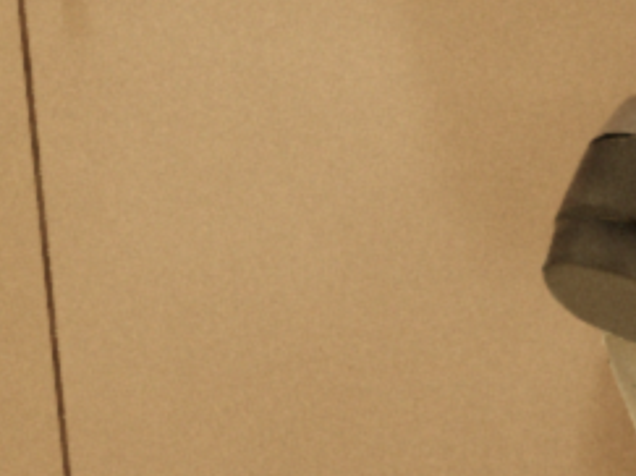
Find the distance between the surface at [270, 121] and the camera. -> 201 centimetres
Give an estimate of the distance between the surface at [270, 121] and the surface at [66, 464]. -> 32 centimetres
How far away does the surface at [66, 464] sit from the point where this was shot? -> 221 centimetres
